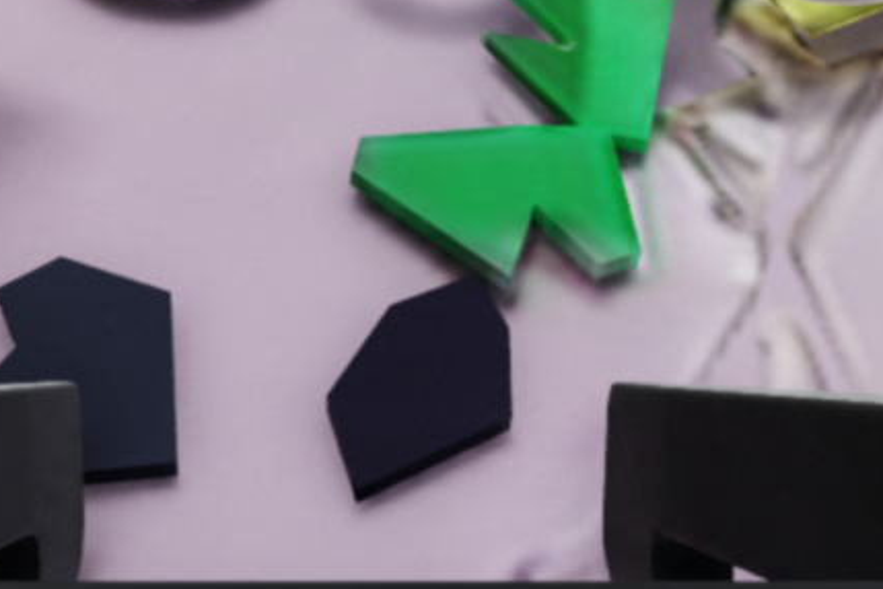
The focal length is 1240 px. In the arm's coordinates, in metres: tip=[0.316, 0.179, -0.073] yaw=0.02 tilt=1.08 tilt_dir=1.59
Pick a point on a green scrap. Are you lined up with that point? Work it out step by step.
Green scrap: pixel (464, 213)
Going straight down, the gripper lands at: (342, 524)
Offset right in the picture: about 0.013 m
Offset up in the picture: about 0.035 m
Picture right, in the arm's axes = (cos(yaw), sin(yaw)) = (cos(0.02), sin(0.02)) = (1.000, 0.020)
Picture up, in the arm's axes = (-sin(yaw), cos(yaw)) = (-0.020, 1.000)
Move = offset right * picture right + offset up * picture up = 0.013 * (1.000, 0.020) + 0.035 * (-0.020, 1.000) = (0.012, 0.035) m
Goal = tip + move = (0.316, 0.179) + (0.012, 0.035) = (0.328, 0.214) m
Distance to move = sqrt(0.012^2 + 0.035^2) = 0.037 m
Lined up (within 0.02 m)? 0.037 >= 0.02, so no
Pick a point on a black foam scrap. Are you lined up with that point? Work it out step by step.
Black foam scrap: pixel (402, 421)
Going straight down, the gripper lands at: (342, 524)
Offset right in the picture: about 0.005 m
Offset up in the picture: about 0.009 m
Picture right, in the arm's axes = (cos(yaw), sin(yaw)) = (cos(0.02), sin(0.02)) = (1.000, 0.020)
Picture up, in the arm's axes = (-sin(yaw), cos(yaw)) = (-0.020, 1.000)
Move = offset right * picture right + offset up * picture up = 0.005 * (1.000, 0.020) + 0.009 * (-0.020, 1.000) = (0.005, 0.009) m
Goal = tip + move = (0.316, 0.179) + (0.005, 0.009) = (0.321, 0.188) m
Distance to move = sqrt(0.005^2 + 0.009^2) = 0.010 m
Lined up (within 0.02 m)? 0.010 < 0.02, so yes
